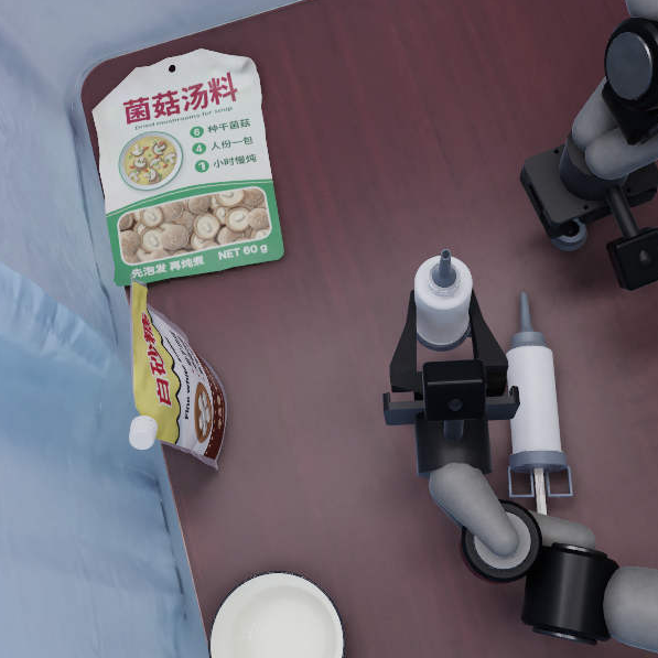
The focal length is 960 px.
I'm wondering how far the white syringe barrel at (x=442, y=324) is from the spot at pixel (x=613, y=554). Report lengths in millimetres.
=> About 295 mm
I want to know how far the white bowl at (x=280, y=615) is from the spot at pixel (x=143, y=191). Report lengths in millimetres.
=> About 454 mm
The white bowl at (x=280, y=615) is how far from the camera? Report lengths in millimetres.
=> About 884 mm
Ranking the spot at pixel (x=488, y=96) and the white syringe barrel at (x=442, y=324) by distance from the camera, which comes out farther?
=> The spot at pixel (x=488, y=96)
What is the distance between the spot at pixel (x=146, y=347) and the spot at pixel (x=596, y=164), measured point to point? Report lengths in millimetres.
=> About 392 mm
